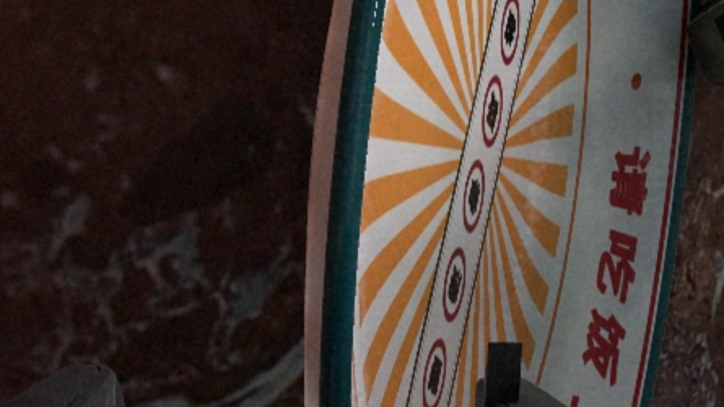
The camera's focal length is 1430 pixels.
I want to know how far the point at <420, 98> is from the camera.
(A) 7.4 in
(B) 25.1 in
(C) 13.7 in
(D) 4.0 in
(A)
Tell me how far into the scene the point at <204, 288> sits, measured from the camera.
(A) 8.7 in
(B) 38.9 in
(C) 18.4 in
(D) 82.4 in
(A)
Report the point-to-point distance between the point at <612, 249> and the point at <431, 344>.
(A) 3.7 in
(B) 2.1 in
(A)
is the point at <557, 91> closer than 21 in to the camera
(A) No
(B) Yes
(B)
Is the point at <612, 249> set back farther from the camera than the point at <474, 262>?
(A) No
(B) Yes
(B)
